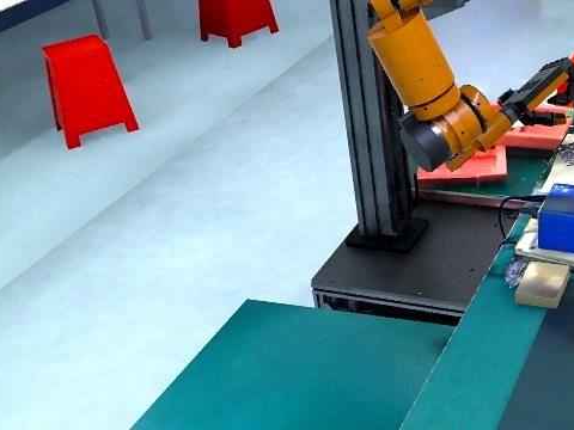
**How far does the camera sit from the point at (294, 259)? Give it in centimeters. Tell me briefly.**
The depth is 324 cm.

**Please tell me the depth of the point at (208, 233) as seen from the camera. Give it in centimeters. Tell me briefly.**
Maybe 352 cm.

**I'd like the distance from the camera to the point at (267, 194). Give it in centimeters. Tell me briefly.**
Close to 375 cm.

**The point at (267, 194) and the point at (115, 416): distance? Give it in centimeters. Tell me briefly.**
Around 138 cm, point to point.

